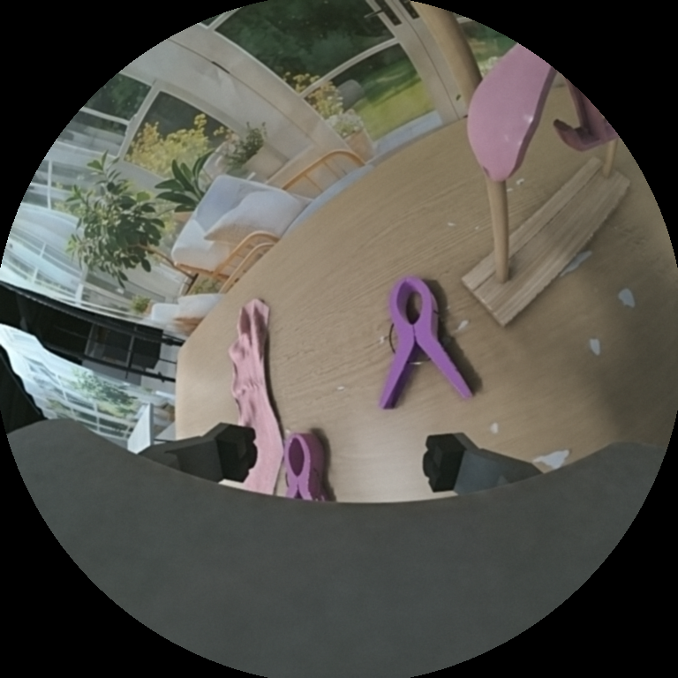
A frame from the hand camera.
Of the spot at (248, 401) and the pink clothes hanger at (509, 130), the one with the larger depth is the spot at (248, 401).
From the camera's viewpoint, the closer of the purple clothes peg at (406, 347) and the spot at (159, 536) is the spot at (159, 536).
Measured from the camera, the wooden rack at (553, 230) is 171 mm away.
The estimated depth of the spot at (477, 205) from the camera is 250 mm.
Checking the spot at (237, 350) against the spot at (279, 363), the farther from the camera turns out to be the spot at (237, 350).
The distance separating the pink clothes hanger at (509, 130) and the wooden rack at (553, 230) is roughly 250 mm.
